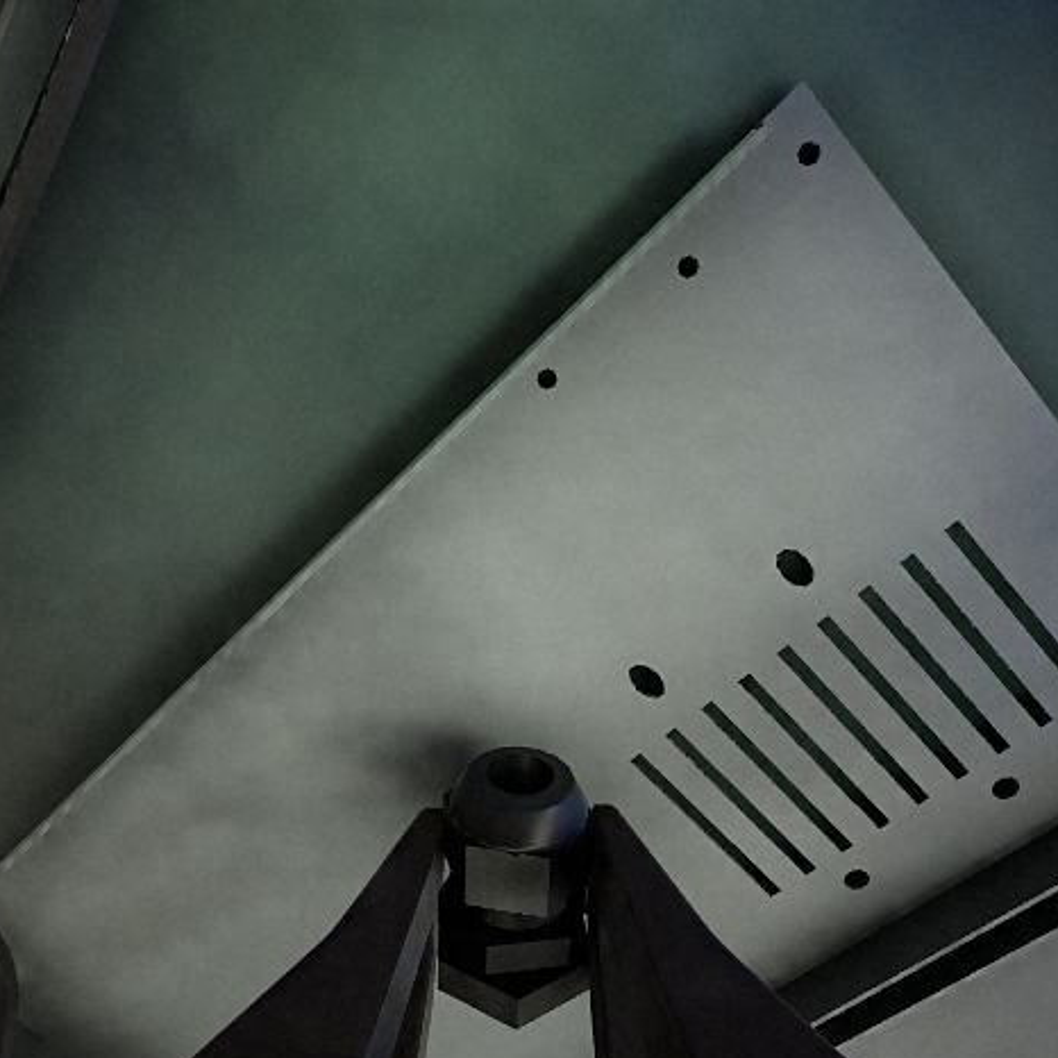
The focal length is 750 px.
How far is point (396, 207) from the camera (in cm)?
9.8
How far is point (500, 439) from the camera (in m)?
0.10
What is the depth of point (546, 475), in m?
0.10
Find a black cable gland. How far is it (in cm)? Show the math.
Pixel: (491, 943)
Opposite edges: (443, 885), (587, 891)
Size in pixels = √((587 - 443)² + (891 - 885)²) = 144 px
True size ≈ 2.0 cm
Depth = focal length × true size / size in pixels = 750 × 2.0 / 144 = 10.4 cm
